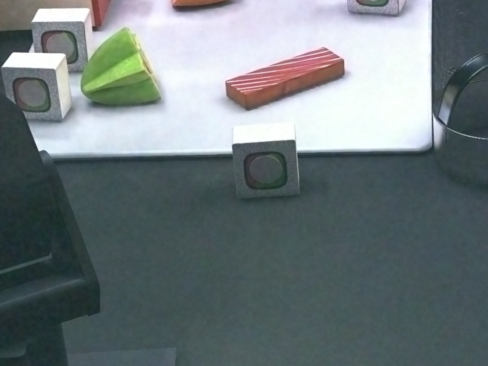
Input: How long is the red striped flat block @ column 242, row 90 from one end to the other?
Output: 78 mm
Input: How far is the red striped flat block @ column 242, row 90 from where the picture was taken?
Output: 1079 mm
